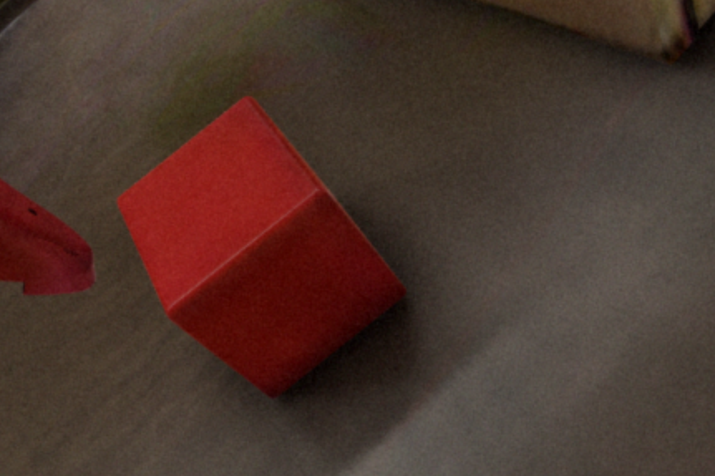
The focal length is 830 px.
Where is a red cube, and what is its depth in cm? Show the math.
Position in the image: (289, 302)
Endpoints: (170, 155), (329, 354)
Size in the image = sqrt((329 - 170)**2 + (354 - 155)**2) = 255 px
True size ~ 5.2 cm
Depth = focal length * true size / size in the image = 830 * 5.2 / 255 = 16.9 cm
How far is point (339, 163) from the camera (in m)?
0.202
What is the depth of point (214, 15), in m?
0.267
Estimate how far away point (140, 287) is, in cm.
21.1
